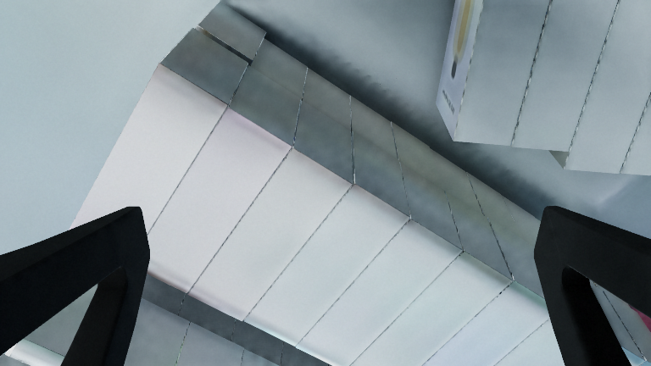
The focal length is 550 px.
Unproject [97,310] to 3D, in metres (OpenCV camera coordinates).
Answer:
(-0.045, 0.025, 0.110)

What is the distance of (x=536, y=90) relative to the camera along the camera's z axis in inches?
10.04

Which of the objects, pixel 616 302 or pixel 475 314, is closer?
pixel 475 314

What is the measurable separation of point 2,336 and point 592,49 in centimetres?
24.9

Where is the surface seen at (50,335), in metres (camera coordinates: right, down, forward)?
(-0.100, 0.055, 0.201)

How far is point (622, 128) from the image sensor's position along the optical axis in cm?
26.4

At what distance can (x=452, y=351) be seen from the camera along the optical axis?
26.5 cm

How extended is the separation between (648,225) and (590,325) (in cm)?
28.8

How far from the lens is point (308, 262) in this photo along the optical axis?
240 mm

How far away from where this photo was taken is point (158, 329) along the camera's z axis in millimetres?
244

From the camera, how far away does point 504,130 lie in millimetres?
265

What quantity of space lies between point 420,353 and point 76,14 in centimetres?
24.7

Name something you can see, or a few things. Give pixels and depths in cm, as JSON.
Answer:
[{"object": "packed box", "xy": [574, 38], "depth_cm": 24.3}]

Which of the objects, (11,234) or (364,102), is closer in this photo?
(364,102)

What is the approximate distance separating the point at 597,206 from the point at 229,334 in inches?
9.31

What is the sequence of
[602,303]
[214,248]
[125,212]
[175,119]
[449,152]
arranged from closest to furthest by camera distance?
[125,212], [175,119], [214,248], [602,303], [449,152]

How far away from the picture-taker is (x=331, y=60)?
0.992 feet

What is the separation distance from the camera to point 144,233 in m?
0.125
